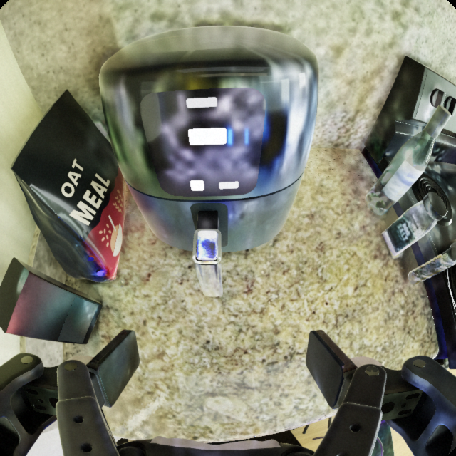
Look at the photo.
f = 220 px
Q: Along the approach direction, how far is the small container at x=409, y=231 past the fingertips (centimetres)? Just the number.
A: 22.2
Q: Is the gripper pointing at the point at x=270, y=293 tightly enough, meaning within 5 cm?
A: no
Q: left or right to line up w/ the small jar at x=439, y=267?
A: right
